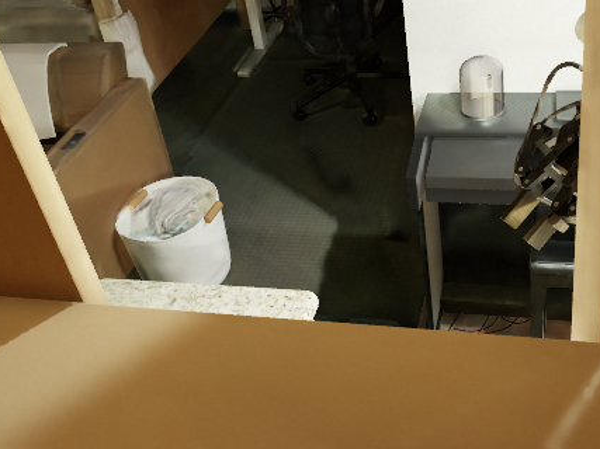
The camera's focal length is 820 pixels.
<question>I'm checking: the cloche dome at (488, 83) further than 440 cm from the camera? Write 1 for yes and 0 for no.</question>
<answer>0</answer>
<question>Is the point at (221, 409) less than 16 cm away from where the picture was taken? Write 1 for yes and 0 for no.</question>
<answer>0</answer>
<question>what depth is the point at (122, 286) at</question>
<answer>It's 176.2 cm away.</answer>
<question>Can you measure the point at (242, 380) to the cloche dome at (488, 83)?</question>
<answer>approx 211.2 cm</answer>
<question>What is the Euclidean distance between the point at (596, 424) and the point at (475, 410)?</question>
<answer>It's about 4.8 cm.</answer>
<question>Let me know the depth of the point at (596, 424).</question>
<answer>I'd estimate 32.4 cm.</answer>
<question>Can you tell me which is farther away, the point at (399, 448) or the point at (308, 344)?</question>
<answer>The farther one is the point at (308, 344).</answer>
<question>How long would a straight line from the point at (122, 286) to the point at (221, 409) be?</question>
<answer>Around 144.1 cm, point to point.</answer>
